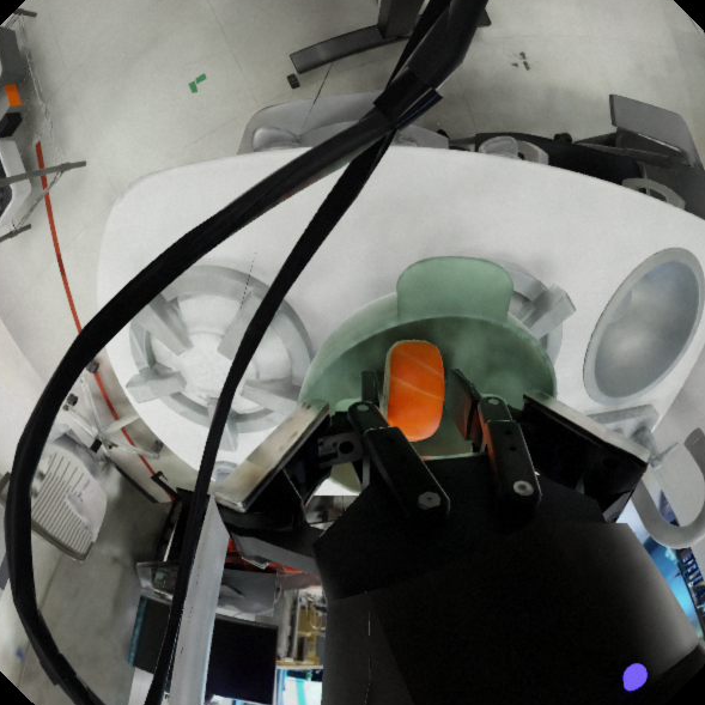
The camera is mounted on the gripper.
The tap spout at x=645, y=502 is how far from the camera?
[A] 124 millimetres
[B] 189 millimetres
B
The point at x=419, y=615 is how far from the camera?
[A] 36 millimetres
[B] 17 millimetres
A
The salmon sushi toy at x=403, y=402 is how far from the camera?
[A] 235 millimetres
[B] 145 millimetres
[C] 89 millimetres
B
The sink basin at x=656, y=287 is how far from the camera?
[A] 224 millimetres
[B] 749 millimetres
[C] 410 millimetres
A
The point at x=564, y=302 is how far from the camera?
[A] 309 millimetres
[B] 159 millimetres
B
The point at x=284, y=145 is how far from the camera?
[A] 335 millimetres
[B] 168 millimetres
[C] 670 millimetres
B
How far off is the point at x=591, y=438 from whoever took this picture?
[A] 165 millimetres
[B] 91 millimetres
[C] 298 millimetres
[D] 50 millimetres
B
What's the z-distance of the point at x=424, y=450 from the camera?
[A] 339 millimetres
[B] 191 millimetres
B
